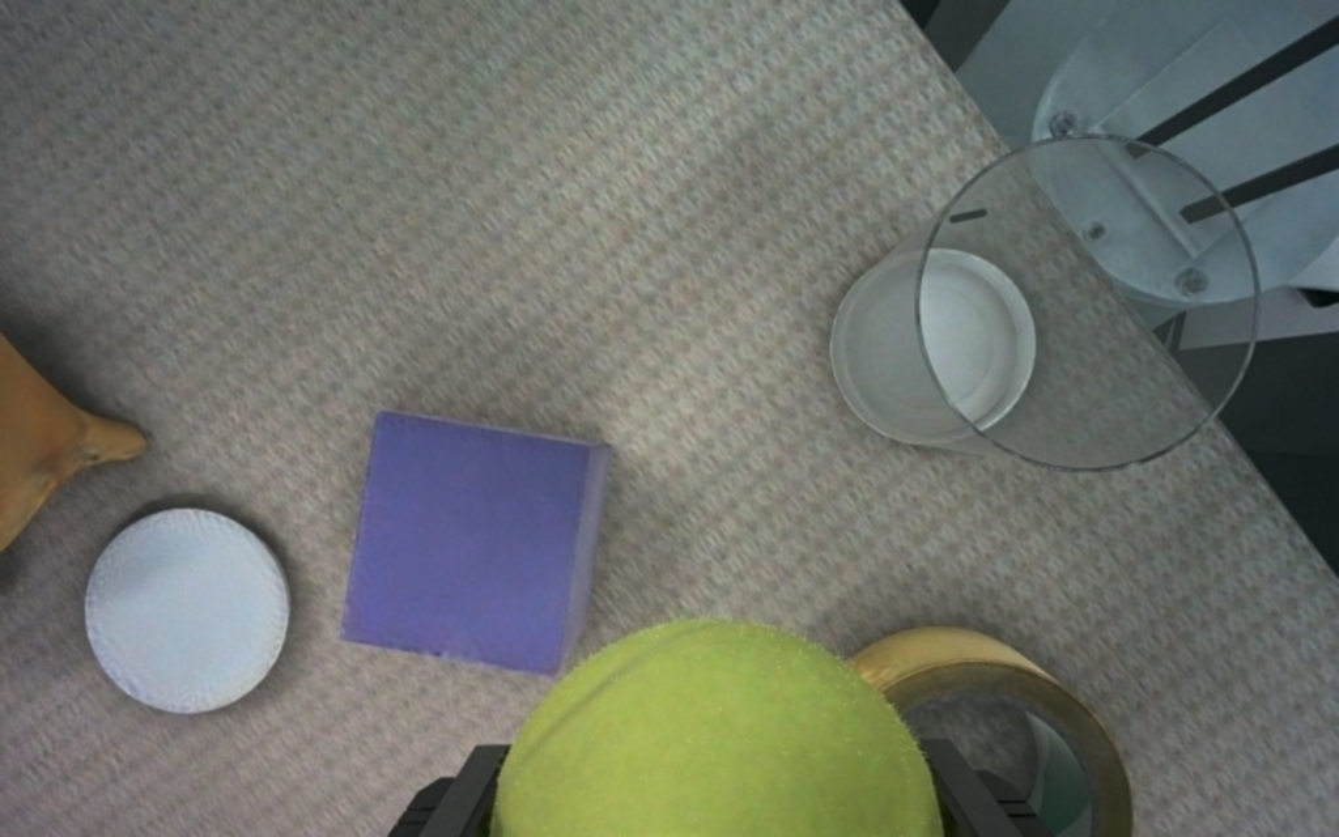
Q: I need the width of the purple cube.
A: It measures about 8.4 cm.
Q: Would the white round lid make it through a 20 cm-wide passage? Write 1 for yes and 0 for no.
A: 1
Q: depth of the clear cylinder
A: The clear cylinder sits about 26.2 cm away.
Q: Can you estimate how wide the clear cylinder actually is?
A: roughly 9.4 cm
